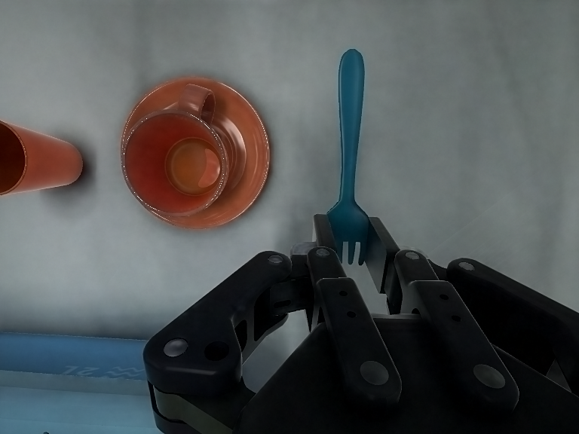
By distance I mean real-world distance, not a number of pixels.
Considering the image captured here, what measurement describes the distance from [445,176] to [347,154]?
10.1 centimetres

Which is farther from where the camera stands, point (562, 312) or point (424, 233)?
point (424, 233)

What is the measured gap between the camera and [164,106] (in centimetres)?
21.3

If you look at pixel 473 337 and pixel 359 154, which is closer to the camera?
pixel 473 337

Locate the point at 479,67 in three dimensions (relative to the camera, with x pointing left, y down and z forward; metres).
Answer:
(-0.125, -0.099, 0.211)

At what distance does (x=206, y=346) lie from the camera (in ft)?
0.26

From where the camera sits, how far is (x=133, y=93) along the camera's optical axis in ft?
0.71

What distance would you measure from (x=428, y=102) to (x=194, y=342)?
0.21 metres

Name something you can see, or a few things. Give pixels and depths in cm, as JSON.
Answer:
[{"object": "blue toy fork", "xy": [348, 224], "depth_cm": 16.1}, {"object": "red cup", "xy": [159, 174], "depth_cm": 21.0}]

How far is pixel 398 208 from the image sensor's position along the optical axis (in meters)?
0.22

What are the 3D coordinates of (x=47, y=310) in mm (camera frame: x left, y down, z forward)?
(177, 69, 235)

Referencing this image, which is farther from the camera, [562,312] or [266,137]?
[266,137]

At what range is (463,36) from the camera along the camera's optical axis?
20.9 centimetres

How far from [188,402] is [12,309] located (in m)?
0.24

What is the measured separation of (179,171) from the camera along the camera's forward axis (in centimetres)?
21.7

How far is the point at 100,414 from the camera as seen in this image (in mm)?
134

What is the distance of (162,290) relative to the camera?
0.23 metres

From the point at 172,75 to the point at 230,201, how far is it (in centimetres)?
9.3
